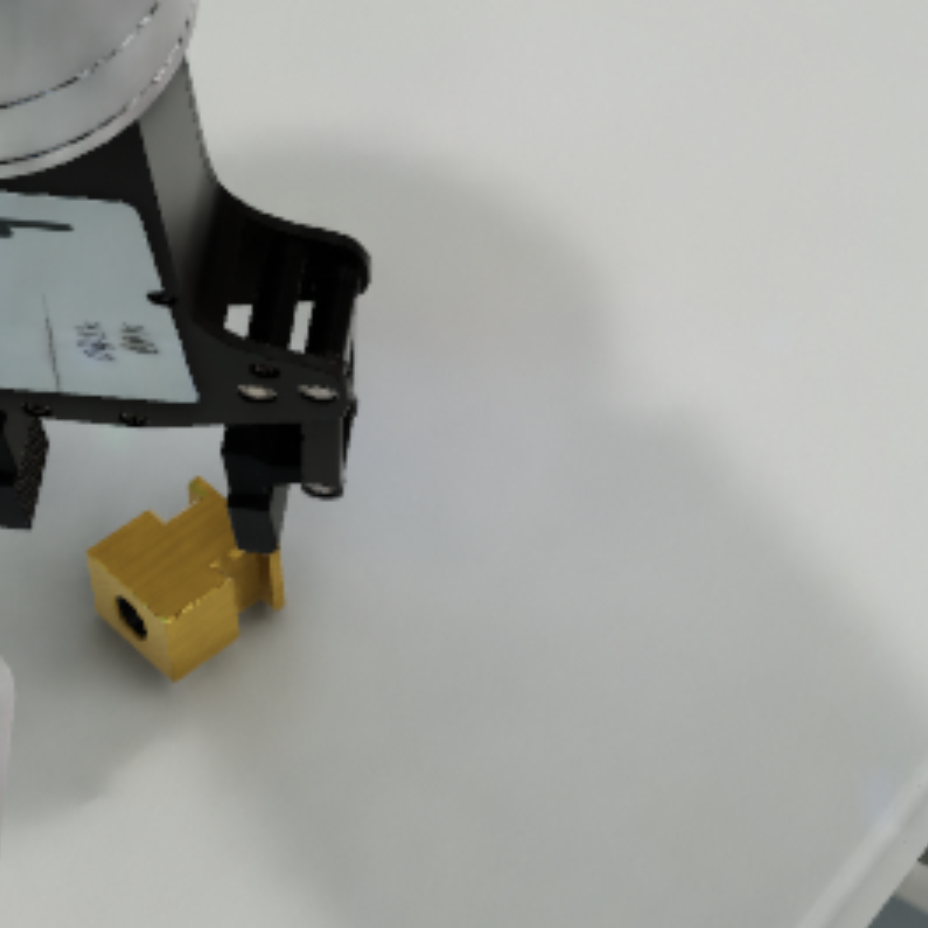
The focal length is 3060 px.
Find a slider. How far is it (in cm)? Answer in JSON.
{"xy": [173, 583], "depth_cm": 56.2}
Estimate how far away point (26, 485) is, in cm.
55.0
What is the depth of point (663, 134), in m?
0.661
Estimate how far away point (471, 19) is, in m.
0.690
